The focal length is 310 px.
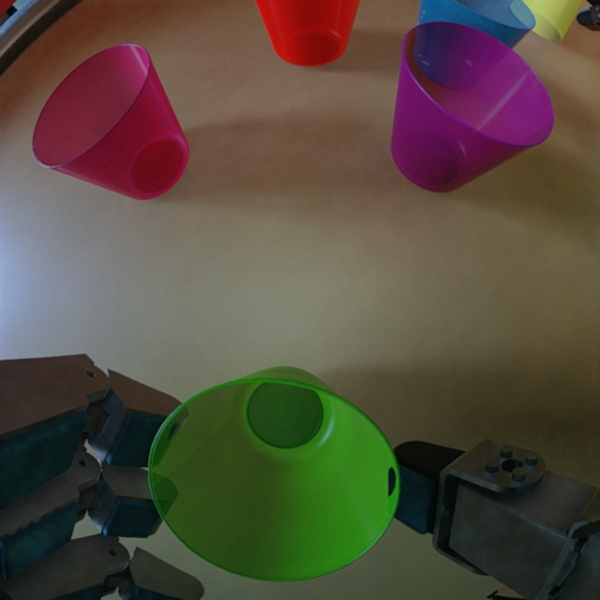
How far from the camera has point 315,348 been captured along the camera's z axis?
173 mm

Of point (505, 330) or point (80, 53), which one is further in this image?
point (80, 53)

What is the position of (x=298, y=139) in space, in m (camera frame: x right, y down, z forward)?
(-0.001, -0.105, 0.180)

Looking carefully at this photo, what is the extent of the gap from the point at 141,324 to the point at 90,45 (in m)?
0.340

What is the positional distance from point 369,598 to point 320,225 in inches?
11.44

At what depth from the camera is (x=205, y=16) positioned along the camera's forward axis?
0.637 ft

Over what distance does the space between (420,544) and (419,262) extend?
203mm

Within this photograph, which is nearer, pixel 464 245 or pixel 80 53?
pixel 464 245

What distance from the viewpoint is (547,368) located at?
163 mm

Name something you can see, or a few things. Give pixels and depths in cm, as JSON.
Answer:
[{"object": "pink plastic cup", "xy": [80, 126], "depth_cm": 13.4}, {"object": "green plastic cup", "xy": [291, 516], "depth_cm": 11.0}, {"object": "purple plastic cup", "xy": [456, 114], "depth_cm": 15.4}]

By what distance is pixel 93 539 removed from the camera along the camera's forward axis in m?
0.069

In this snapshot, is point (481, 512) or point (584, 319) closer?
point (481, 512)

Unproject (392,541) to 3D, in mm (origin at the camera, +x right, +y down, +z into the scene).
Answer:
(66, 172, 162)

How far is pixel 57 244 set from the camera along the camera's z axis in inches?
7.39

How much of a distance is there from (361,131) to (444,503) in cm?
20.3

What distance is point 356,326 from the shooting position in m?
0.172

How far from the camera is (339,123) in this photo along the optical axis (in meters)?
0.180

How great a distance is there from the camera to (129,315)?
0.592 feet
